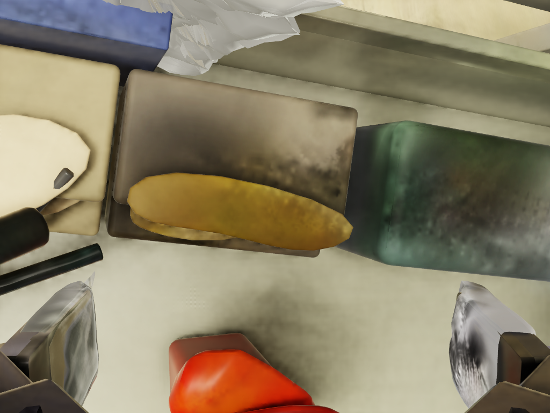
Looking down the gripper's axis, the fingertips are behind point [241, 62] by 26.2 cm.
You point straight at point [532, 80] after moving 14.5 cm right and 6.1 cm up.
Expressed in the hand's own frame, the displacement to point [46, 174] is 10.5 cm left, 1.8 cm up and 12.3 cm forward.
